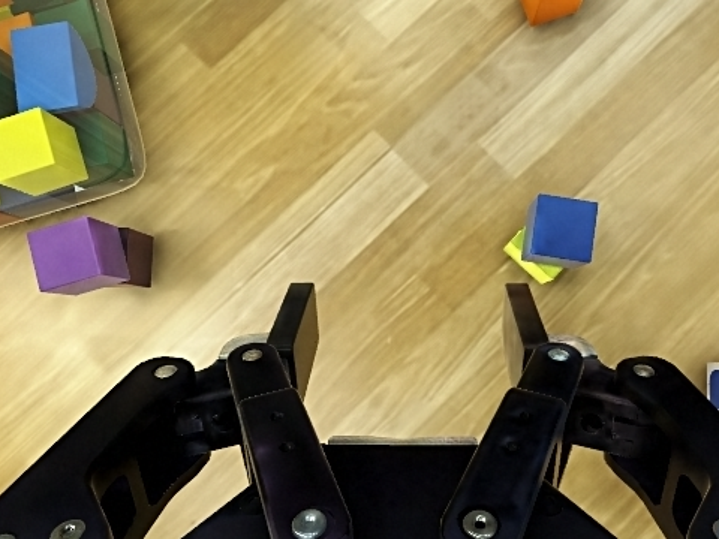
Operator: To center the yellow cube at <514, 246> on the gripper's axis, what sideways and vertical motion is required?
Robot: To center the yellow cube at <514, 246> on the tool axis, the gripper moves 4.5 cm to the right and 1.5 cm down.
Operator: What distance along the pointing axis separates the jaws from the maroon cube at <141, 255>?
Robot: Roughly 9.0 cm.
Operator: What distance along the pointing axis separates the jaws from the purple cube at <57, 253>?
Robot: Roughly 5.4 cm.
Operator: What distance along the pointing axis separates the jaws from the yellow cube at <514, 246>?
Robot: Roughly 8.0 cm.
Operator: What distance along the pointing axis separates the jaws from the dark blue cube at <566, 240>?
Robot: Roughly 5.7 cm.
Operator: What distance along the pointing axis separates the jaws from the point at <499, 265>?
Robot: Roughly 9.8 cm.
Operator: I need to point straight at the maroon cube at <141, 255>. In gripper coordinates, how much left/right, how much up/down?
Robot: Go 12.8 cm to the left and 2.4 cm down.
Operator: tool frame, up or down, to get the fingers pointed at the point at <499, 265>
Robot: In the end effector's frame, the vertical direction toward the point at <499, 265> is down.
